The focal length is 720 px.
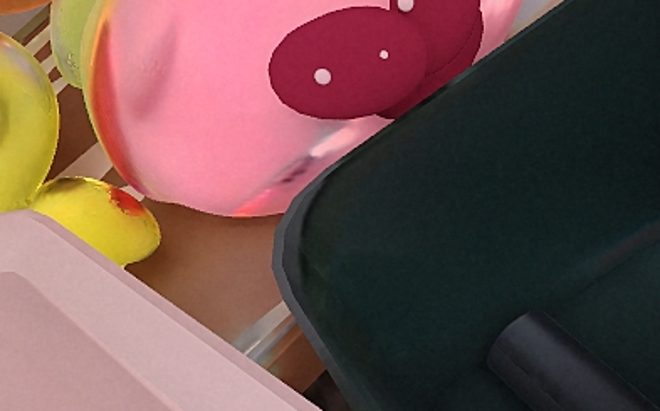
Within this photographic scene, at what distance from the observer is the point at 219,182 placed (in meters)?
0.26

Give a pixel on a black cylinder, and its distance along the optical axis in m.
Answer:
(590,396), 0.251 m

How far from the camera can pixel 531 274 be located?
28.2 centimetres

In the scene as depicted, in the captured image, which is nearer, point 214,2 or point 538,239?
point 214,2

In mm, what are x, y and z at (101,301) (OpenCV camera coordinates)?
(-46, 19, 141)

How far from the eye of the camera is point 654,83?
24.7cm

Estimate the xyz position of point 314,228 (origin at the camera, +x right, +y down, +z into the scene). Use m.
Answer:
(-0.005, 0.007, 0.213)

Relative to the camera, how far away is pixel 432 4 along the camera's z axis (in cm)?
22.7

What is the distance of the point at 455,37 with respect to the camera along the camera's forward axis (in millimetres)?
232

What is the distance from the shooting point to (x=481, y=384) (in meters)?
0.30

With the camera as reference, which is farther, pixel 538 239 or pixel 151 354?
pixel 538 239

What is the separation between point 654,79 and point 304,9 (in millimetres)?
115

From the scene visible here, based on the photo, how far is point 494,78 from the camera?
0.710ft

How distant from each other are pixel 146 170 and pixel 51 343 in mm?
98

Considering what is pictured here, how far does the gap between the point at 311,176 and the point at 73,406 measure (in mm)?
113

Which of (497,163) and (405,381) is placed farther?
(405,381)

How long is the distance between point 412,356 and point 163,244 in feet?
0.41

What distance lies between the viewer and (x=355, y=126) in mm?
245
